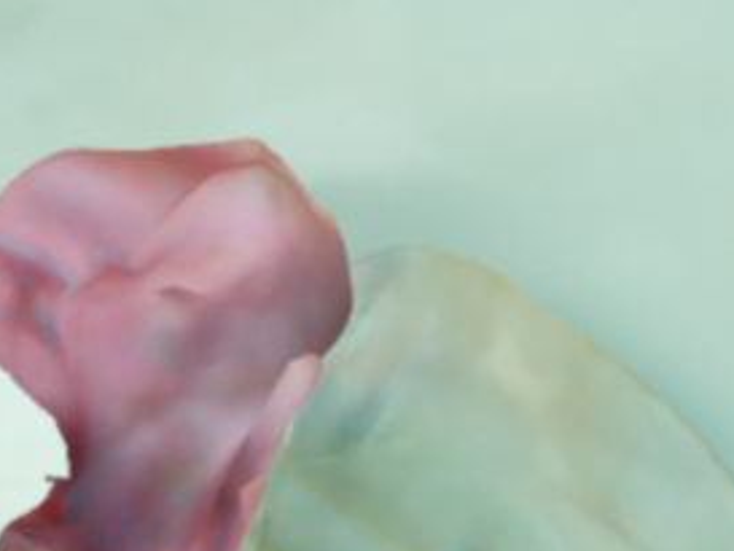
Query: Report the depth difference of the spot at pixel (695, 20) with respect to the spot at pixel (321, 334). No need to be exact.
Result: I'd say 24 cm.
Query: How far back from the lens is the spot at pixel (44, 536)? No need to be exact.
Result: Approximately 50 cm.
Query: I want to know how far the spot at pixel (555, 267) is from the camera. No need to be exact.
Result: Estimated at 66 cm.
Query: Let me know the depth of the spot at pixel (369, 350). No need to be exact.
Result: Close to 54 cm.
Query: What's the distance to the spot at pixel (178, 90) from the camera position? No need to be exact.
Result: That's 73 cm.
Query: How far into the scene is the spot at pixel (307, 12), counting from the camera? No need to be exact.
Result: About 77 cm from the camera.
